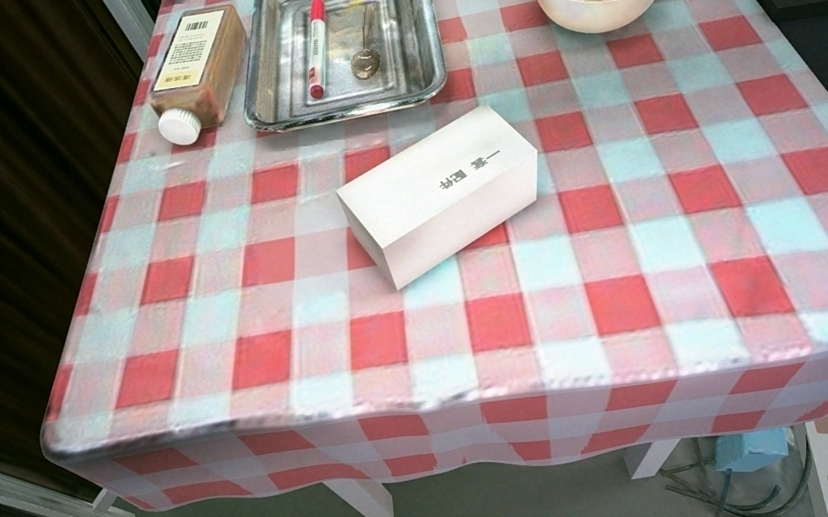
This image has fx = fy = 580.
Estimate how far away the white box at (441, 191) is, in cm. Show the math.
Physical size ≈ 13.4 cm
Opposite edges: (361, 244), (523, 138)
Size in the image = √((523 − 361)² + (244 − 138)²) = 194 px
Depth = focal length × physical size ÷ size in the image = 580 × 13.4 ÷ 194 = 40.1 cm
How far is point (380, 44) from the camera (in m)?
0.570
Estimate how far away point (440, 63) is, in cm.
50.2
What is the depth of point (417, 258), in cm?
39.5
